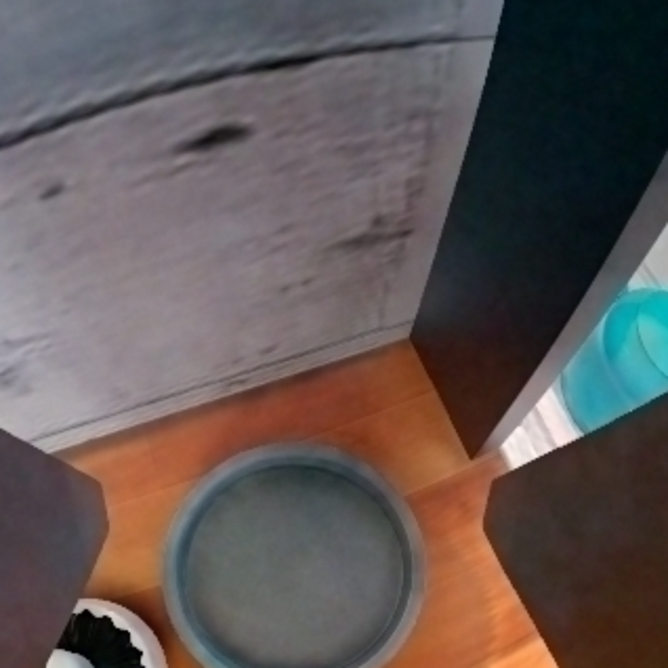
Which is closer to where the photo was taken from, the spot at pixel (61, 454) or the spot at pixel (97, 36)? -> spot at pixel (97, 36)
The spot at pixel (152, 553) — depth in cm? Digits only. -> 15.0
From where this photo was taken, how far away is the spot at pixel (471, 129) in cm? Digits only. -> 11.1
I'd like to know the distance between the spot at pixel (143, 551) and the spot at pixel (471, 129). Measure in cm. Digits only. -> 14.8
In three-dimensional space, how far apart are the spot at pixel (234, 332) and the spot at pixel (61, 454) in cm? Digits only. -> 7.8
